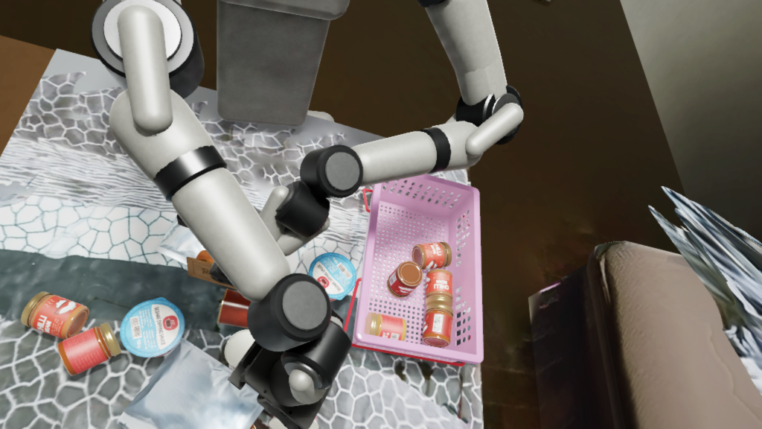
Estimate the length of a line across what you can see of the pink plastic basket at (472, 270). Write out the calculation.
Actual size ≈ 21.1 cm
Edges: (363, 259), (481, 275)
Size in pixels = √((481 − 363)² + (275 − 259)²) = 119 px
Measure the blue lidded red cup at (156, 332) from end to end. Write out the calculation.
Actual size ≈ 8.1 cm
Edges: (132, 308), (172, 348)
Size in pixels = √((172 − 132)² + (348 − 308)²) = 57 px
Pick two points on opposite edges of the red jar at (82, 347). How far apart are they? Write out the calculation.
Actual size ≈ 4.8 cm
Edges: (76, 334), (91, 367)
Size in pixels = √((91 − 76)² + (367 − 334)²) = 36 px
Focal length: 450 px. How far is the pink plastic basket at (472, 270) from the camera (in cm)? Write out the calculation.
Depth = focal length × actual size / size in pixels = 450 × 21.1 / 119 = 79.8 cm
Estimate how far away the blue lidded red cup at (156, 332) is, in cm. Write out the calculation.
Depth = focal length × actual size / size in pixels = 450 × 8.1 / 57 = 63.9 cm
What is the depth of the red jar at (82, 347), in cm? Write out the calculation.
Depth = focal length × actual size / size in pixels = 450 × 4.8 / 36 = 60.0 cm
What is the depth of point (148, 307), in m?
0.643
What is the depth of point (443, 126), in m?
0.638
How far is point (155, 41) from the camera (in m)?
0.383
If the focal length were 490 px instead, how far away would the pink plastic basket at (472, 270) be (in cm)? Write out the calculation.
Depth = focal length × actual size / size in pixels = 490 × 21.1 / 119 = 86.9 cm
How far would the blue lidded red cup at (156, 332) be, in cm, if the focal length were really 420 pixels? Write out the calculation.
Depth = focal length × actual size / size in pixels = 420 × 8.1 / 57 = 59.7 cm
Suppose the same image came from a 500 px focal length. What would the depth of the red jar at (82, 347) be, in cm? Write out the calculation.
Depth = focal length × actual size / size in pixels = 500 × 4.8 / 36 = 66.7 cm
